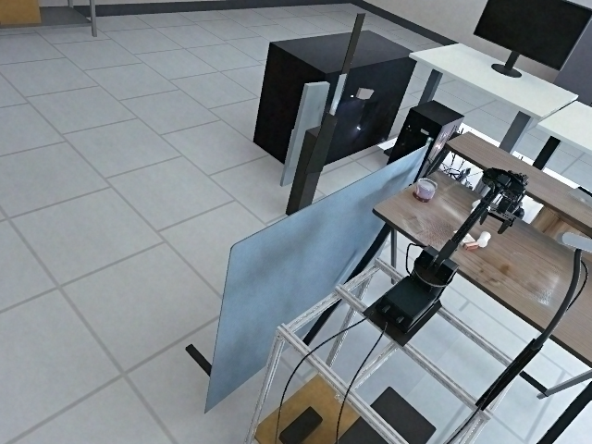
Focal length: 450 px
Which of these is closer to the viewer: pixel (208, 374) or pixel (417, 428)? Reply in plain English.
Pixel (417, 428).
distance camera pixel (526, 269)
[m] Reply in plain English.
Maybe 1.37 m.
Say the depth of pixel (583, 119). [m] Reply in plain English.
The depth is 2.53 m.
